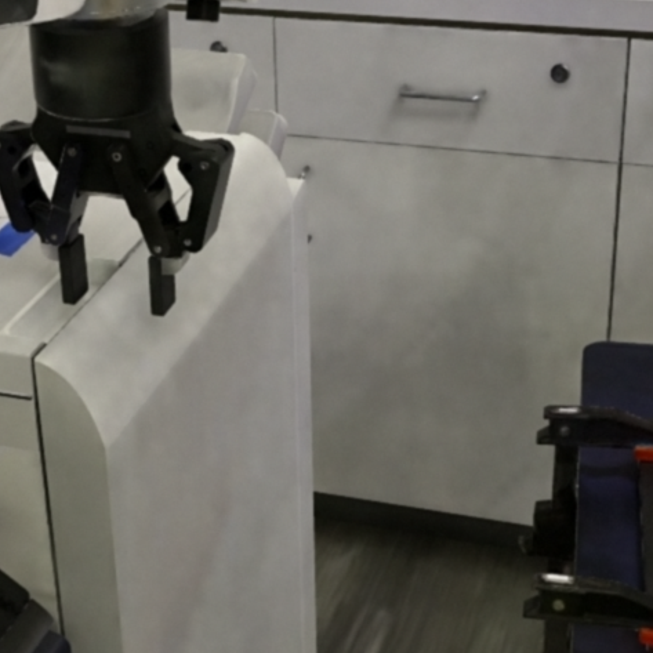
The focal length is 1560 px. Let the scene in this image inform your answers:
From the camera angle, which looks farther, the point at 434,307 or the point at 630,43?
the point at 434,307

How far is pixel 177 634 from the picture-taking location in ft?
3.302

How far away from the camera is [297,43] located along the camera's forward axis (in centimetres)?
200.6

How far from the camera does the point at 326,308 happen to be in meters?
2.175

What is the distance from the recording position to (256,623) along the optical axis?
3.865 feet

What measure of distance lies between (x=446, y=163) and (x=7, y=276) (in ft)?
3.835

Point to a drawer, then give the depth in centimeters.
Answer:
(450,93), 197.8 centimeters

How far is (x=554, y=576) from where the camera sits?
980 mm

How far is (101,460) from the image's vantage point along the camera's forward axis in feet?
2.802

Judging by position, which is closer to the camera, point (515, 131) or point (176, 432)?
point (176, 432)

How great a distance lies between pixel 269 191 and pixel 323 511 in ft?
4.508

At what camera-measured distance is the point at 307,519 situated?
1.310m

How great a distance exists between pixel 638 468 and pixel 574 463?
0.151 feet

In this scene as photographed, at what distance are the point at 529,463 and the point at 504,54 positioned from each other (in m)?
0.589

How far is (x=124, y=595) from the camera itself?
90.5 cm

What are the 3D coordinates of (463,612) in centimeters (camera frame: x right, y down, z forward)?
(19.2, 40.2, 221.8)

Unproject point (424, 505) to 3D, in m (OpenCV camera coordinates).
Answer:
(0.142, 0.260, 2.279)

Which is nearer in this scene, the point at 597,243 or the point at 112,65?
the point at 112,65
